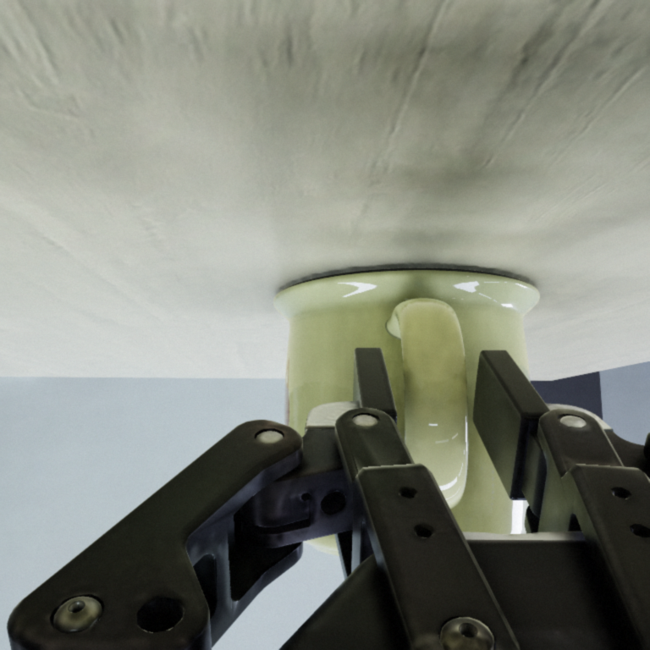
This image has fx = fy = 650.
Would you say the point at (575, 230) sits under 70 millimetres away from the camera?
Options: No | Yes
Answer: No
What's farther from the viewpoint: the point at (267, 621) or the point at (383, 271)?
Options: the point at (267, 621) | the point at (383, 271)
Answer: the point at (267, 621)
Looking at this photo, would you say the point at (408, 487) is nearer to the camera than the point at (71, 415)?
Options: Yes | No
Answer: Yes
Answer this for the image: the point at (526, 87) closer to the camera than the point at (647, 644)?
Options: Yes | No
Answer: No
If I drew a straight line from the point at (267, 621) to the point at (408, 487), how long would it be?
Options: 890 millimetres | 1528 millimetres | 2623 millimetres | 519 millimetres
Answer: 1528 millimetres
